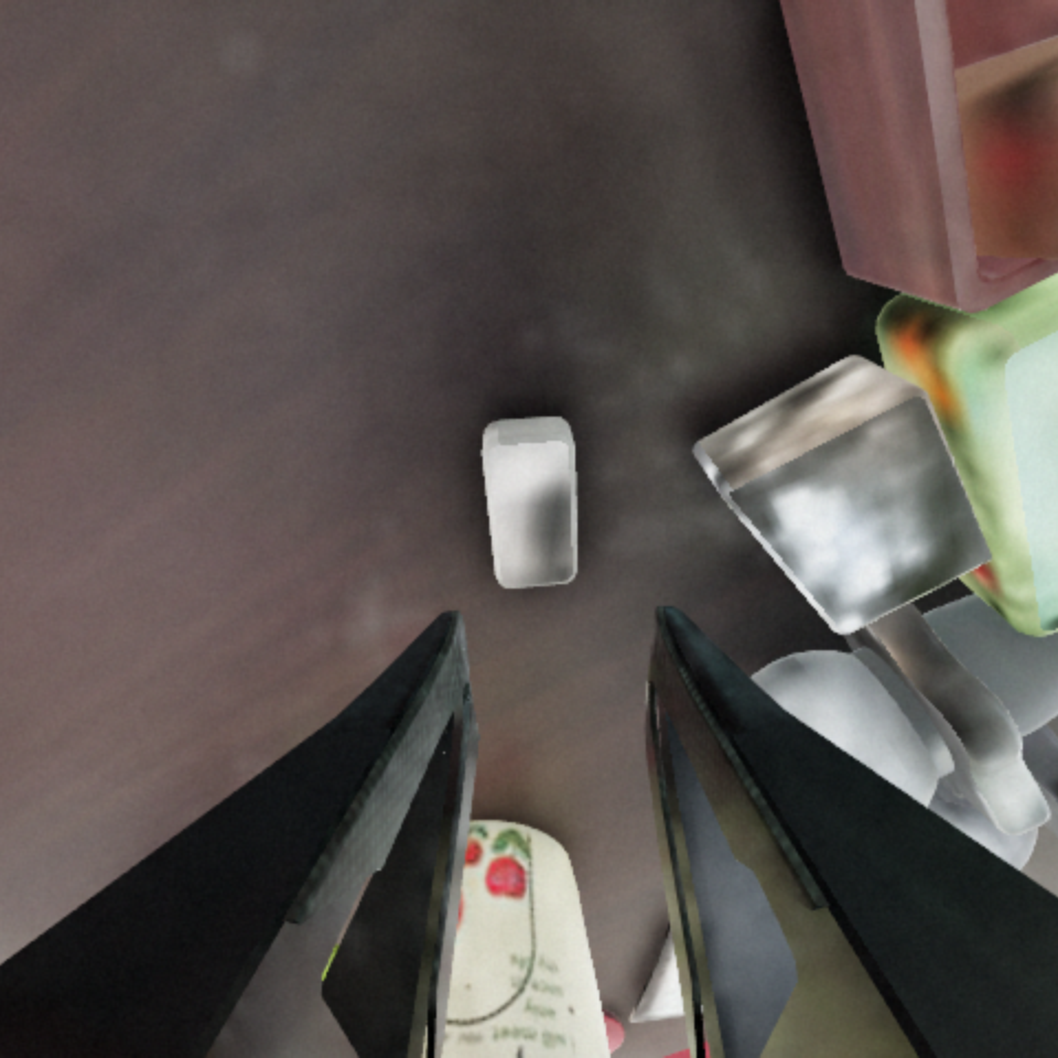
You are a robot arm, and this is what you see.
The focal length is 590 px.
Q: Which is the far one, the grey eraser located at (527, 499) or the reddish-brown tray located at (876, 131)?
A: grey eraser
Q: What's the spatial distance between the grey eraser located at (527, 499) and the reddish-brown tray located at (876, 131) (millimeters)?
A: 93
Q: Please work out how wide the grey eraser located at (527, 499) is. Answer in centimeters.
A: 2.1
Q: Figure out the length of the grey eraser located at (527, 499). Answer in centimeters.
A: 4.3
